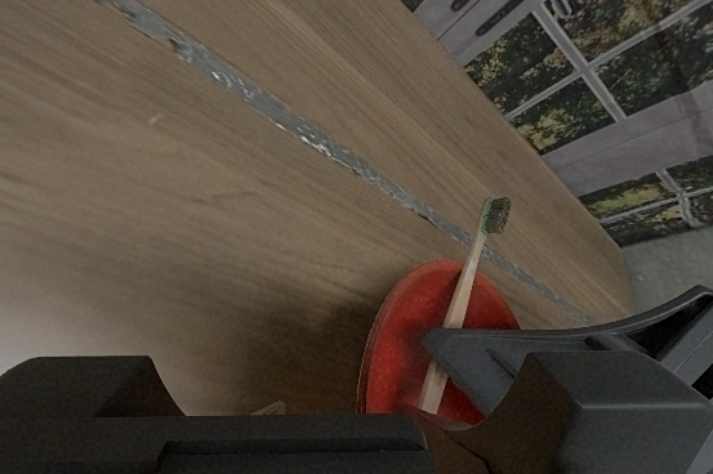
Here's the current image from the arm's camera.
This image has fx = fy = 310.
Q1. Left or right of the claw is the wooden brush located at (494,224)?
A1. Right

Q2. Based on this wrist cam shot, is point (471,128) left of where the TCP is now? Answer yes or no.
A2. No

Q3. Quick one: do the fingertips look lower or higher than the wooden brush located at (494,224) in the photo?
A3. Lower

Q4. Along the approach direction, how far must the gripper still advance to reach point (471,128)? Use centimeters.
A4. 30.7 cm

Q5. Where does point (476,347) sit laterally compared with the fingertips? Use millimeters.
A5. Right: 73 mm

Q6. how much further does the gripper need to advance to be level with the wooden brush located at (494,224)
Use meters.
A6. 0.083 m

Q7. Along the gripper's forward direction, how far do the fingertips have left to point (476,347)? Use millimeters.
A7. 23 mm

